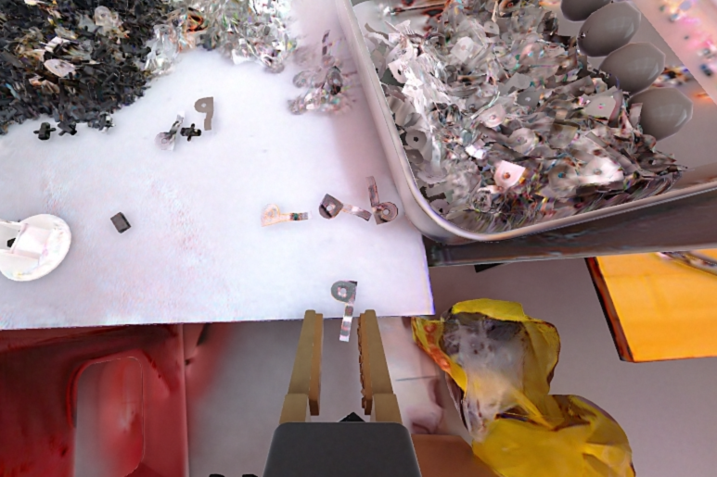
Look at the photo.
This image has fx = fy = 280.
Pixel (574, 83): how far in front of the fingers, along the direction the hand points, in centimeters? 9.2 centimeters
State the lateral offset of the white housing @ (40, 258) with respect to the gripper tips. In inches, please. 5.5 inches to the left
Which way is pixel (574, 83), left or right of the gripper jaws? right
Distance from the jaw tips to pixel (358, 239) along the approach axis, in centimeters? 3.3 centimeters
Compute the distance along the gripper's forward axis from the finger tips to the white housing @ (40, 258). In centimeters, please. 2.2 centimeters
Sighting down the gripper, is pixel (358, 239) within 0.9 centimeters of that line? no
